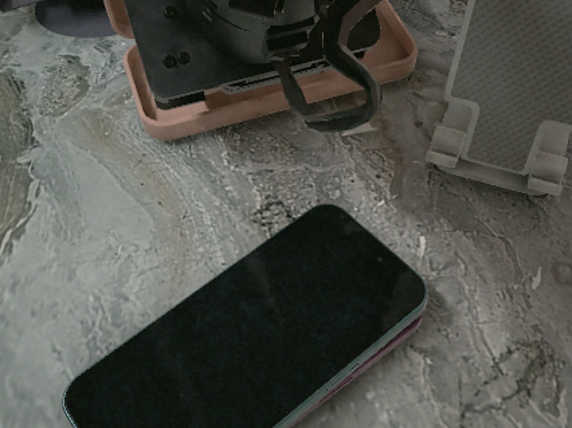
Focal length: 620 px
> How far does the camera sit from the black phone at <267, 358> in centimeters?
The depth is 24.5 cm.
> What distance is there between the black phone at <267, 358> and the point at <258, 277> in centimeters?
Around 3.9 cm.
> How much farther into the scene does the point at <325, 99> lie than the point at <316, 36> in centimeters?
That's about 9.3 cm.
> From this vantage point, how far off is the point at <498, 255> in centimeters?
29.2 cm or so.
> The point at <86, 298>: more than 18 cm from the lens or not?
Yes.
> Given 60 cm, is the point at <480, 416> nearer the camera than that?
Yes.
